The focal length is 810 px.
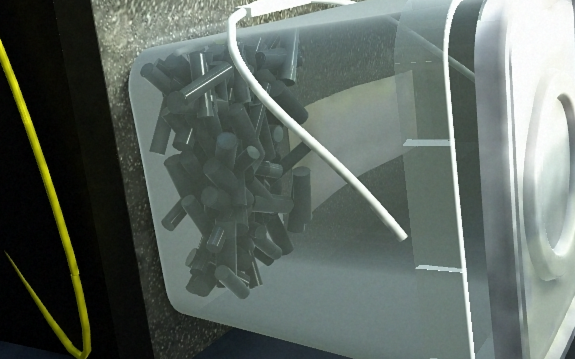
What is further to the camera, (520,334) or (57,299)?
(57,299)

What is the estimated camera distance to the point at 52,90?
0.550m

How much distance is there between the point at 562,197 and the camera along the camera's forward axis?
493mm

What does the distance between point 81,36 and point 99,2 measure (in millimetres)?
25

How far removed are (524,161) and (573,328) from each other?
149 mm

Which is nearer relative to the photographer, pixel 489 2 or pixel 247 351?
pixel 489 2

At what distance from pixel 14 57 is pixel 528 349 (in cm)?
38.7

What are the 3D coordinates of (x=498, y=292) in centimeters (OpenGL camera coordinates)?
(10.7, -5.7, -41.0)

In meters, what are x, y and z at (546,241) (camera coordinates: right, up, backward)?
(0.141, -0.034, -0.439)

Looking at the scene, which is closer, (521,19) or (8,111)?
(521,19)

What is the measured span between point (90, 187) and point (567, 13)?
327mm

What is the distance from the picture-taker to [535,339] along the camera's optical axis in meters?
0.448

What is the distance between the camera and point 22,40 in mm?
552

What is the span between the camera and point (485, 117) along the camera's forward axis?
1.255 feet

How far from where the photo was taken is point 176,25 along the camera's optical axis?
0.563m

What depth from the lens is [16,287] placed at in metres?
0.633

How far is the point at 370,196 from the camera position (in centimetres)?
41.1

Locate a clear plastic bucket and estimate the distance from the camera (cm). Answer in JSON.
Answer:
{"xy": [381, 232], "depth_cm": 44.1}
